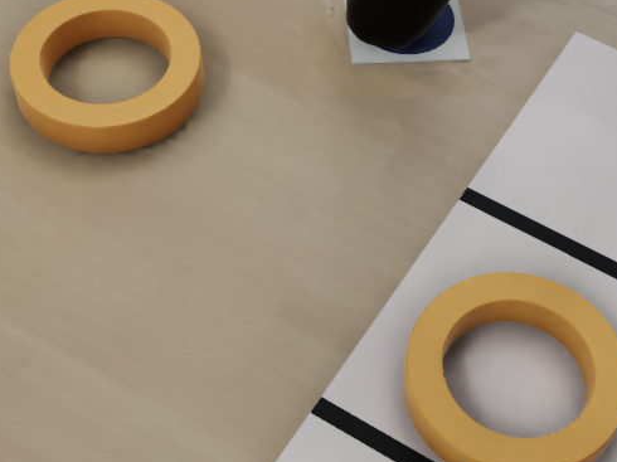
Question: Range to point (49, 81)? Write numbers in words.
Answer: two hundred fifty-four millimetres

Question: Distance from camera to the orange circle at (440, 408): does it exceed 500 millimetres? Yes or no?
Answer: no

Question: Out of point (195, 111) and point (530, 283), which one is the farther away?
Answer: point (195, 111)

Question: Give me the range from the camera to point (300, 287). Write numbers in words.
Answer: two hundred twenty-three millimetres

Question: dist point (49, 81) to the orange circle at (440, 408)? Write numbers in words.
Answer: one hundred twenty-one millimetres

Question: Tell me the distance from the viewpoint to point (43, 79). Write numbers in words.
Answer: two hundred forty-one millimetres

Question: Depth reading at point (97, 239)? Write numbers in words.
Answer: two hundred twenty-nine millimetres

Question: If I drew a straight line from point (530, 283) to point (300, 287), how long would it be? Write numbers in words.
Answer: forty-seven millimetres

